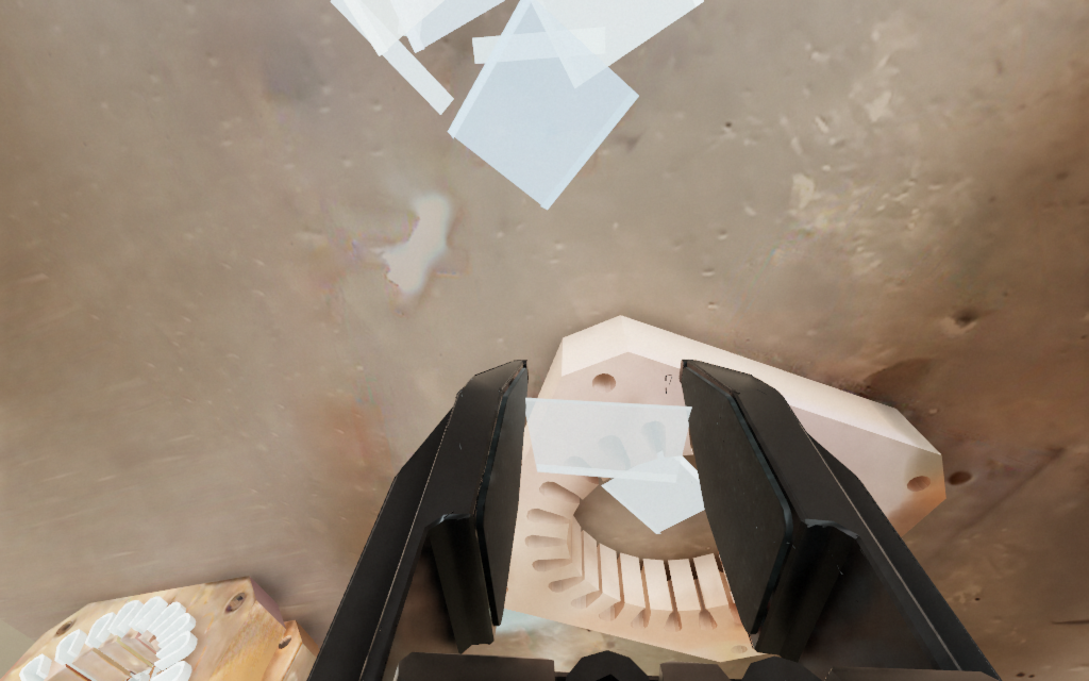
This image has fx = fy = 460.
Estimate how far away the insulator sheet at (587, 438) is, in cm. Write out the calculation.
Real span ~ 3.6 cm
Edge pixels: (530, 436), (684, 444)
Apparent span = sqrt((684 - 530)**2 + (444 - 436)**2) = 154 px
Distance from the camera = focal length * real span / apparent span = 460 * 3.6 / 154 = 10.8 cm
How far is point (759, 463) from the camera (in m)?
0.062
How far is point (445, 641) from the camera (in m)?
0.061
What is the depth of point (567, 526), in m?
0.160
